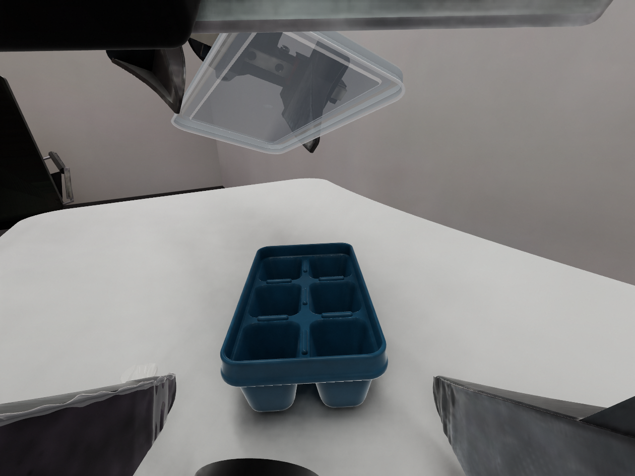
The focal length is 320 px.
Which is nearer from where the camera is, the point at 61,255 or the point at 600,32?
the point at 61,255

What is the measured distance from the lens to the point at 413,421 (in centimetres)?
12.7

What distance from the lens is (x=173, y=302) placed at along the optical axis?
21.8cm

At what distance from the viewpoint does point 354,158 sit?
3.410 ft

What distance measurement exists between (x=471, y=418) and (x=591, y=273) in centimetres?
21.7

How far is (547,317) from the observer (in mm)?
186

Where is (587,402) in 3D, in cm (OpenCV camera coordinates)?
(11.0, 6.7, 13.2)

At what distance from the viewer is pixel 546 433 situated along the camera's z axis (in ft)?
0.20

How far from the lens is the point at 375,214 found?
38.5 cm

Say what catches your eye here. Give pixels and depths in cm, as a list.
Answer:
- dark blue ice cube tray (300, 323): 14.9 cm

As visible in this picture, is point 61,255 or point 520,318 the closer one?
point 520,318

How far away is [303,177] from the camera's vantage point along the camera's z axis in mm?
1450

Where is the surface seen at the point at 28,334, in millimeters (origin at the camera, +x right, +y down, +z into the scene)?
(-171, 57, 191)

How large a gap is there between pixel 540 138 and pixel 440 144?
213 mm

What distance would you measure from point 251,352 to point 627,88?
567mm

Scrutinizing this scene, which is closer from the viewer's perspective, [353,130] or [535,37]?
[535,37]

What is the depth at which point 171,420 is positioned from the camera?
13.2 centimetres

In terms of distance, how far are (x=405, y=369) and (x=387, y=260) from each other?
0.12 meters
